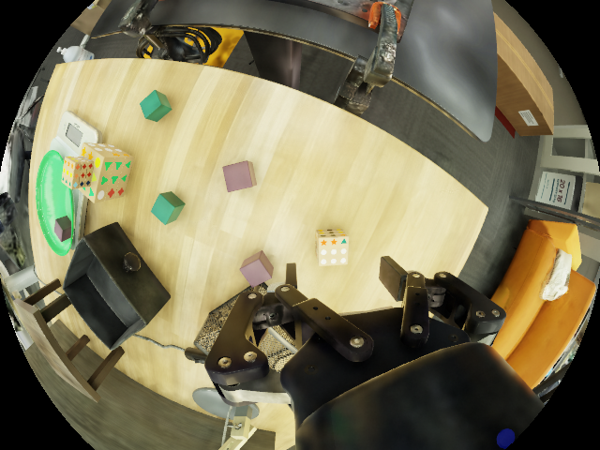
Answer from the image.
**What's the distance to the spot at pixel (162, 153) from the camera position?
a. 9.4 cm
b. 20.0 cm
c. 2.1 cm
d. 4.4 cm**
b

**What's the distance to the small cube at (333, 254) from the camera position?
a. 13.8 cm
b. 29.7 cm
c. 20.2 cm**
c

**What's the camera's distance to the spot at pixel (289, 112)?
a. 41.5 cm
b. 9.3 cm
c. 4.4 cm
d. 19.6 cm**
d

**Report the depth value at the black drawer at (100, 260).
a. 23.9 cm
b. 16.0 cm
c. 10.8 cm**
b

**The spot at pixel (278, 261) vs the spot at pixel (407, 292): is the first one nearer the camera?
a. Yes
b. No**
b

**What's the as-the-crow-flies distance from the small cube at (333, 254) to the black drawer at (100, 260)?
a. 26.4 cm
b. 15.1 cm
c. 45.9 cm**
a

